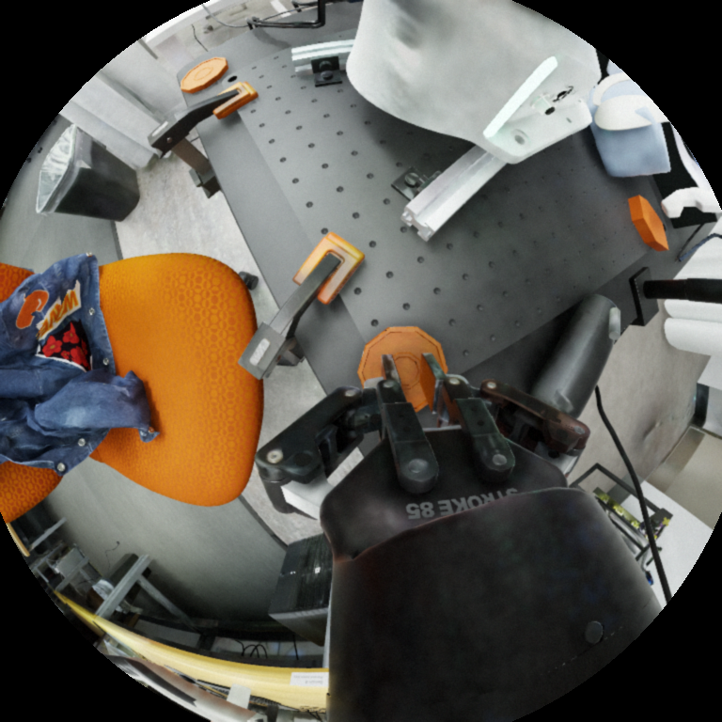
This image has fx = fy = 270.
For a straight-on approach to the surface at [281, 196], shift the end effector 4 inches to the left and 5 inches up.
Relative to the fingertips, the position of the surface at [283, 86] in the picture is higher.
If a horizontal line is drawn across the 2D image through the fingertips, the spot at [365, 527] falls below it.
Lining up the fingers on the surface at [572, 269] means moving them 6 inches to the right and 3 inches up.
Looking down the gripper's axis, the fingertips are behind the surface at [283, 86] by 3 inches.
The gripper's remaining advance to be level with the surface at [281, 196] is 3 inches.
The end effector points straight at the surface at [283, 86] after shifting 4 inches to the left and 10 inches up.
